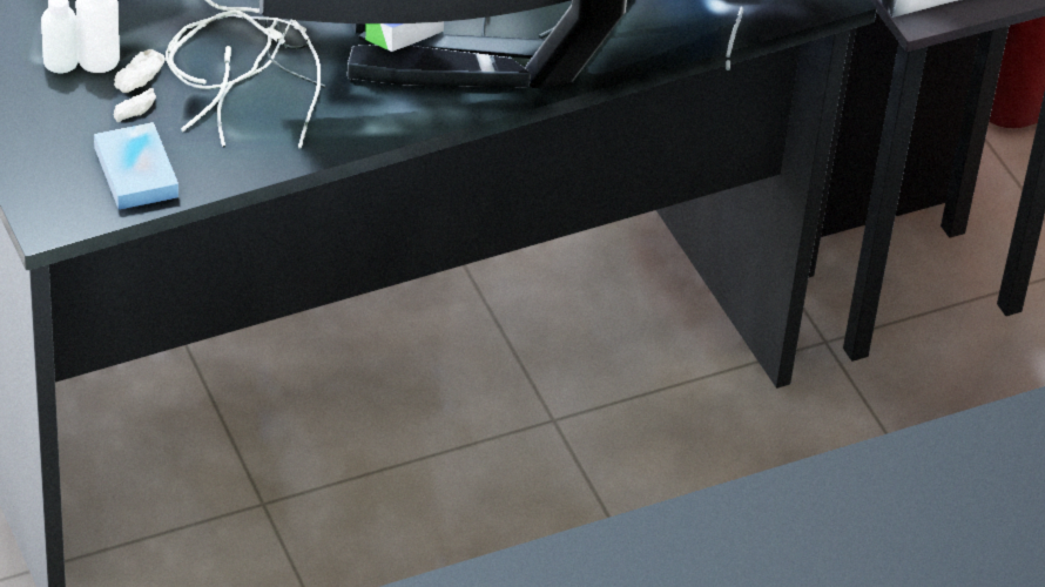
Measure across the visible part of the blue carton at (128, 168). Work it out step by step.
True size ≈ 8.0 cm
Edges: (105, 177), (166, 154)
Size in pixels = sqrt((166 - 105)^2 + (177 - 154)^2) = 65 px
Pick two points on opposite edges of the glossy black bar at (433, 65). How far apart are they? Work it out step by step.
True size ≈ 22.7 cm
Edges: (347, 63), (525, 69)
Size in pixels = sqrt((525 - 347)^2 + (69 - 63)^2) = 178 px
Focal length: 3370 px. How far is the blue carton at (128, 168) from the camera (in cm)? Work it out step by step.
Depth = focal length * true size / size in pixels = 3370 * 8.0 / 65 = 414.8 cm
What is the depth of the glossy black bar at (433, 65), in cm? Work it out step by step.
Depth = focal length * true size / size in pixels = 3370 * 22.7 / 178 = 429.8 cm
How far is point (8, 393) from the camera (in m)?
4.460
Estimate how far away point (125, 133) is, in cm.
417.0
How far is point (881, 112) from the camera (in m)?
5.101
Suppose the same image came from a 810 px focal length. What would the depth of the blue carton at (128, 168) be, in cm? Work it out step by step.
Depth = focal length * true size / size in pixels = 810 * 8.0 / 65 = 99.7 cm
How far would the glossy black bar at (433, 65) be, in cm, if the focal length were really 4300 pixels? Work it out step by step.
Depth = focal length * true size / size in pixels = 4300 * 22.7 / 178 = 548.4 cm
